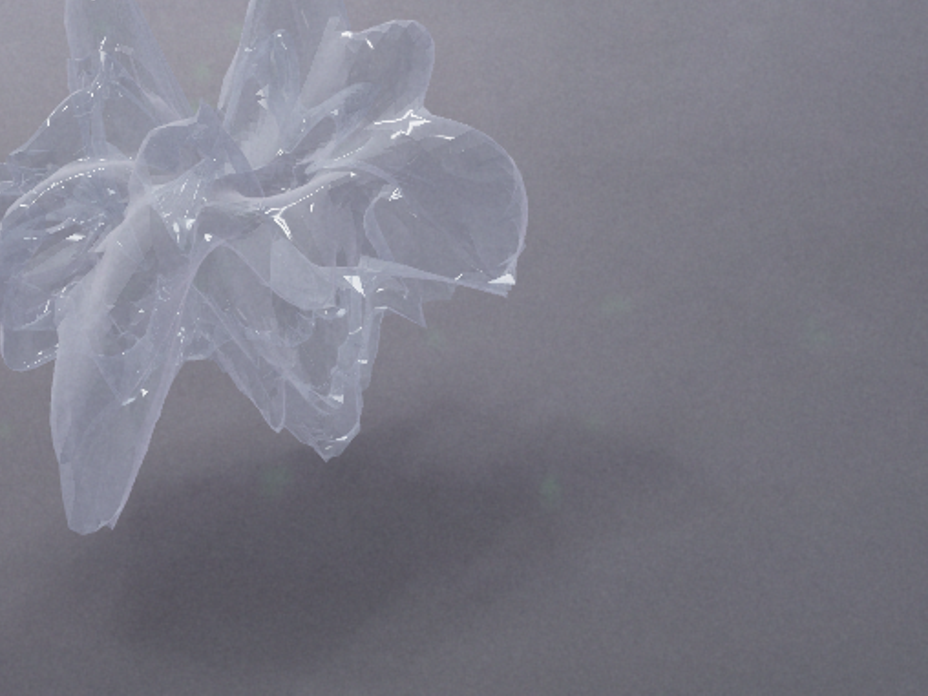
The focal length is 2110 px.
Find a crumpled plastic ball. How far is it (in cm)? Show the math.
Position in the image: (64, 262)
Opposite edges: (0, 343), (432, 68)
Span in the image = √((432 - 0)² + (343 - 68)²) = 512 px
Physical span ≈ 6.1 cm
Distance = focal length × physical span / span in the image = 2110 × 6.1 / 512 = 25.1 cm
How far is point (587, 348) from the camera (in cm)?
27.8
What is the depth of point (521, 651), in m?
0.214
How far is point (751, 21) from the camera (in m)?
0.391
